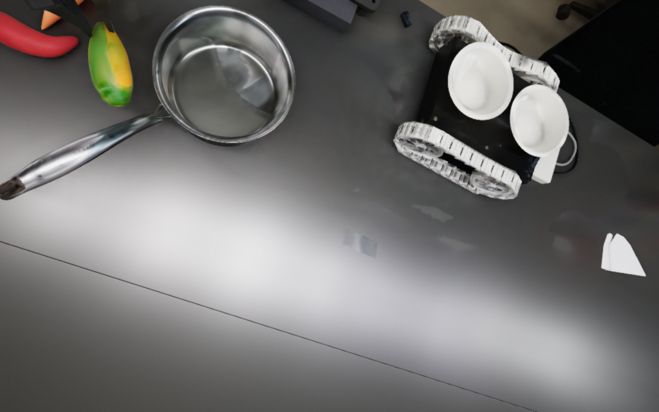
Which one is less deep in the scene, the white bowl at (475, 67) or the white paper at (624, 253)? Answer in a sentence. Between the white bowl at (475, 67) and the white paper at (624, 253), the one more in the foreground is the white bowl.
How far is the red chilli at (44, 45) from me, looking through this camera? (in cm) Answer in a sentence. The red chilli at (44, 45) is at a depth of 48.1 centimetres.
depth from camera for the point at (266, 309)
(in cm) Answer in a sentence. Along the camera's viewing axis, the point at (266, 309) is 57.7 centimetres out.
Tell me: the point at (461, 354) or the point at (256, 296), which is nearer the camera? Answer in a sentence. Between the point at (461, 354) and the point at (256, 296), the lens is nearest to the point at (256, 296).
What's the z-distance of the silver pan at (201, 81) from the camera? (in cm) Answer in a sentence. The estimated depth of the silver pan at (201, 81) from the camera is 55.7 centimetres.
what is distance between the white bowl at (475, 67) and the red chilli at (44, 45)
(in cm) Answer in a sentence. Between the white bowl at (475, 67) and the red chilli at (44, 45), the distance is 62.1 centimetres.
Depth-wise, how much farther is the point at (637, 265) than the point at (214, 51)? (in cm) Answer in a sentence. Compared with the point at (214, 51), the point at (637, 265) is farther from the lens by 23.7 centimetres.
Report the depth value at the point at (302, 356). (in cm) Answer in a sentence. The point at (302, 356) appears at a camera distance of 59.1 centimetres.
